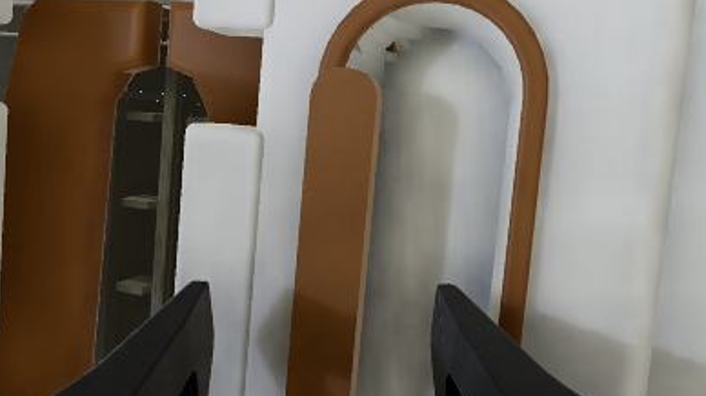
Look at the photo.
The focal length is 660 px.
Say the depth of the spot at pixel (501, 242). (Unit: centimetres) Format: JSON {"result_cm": 12}
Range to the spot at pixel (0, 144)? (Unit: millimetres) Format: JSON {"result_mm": 150}
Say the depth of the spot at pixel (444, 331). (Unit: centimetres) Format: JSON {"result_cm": 10}
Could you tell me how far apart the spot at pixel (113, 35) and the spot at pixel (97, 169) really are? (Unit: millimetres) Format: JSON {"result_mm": 34}
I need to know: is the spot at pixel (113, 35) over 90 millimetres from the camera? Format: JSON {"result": true}
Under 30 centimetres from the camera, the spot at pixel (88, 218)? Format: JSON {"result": true}
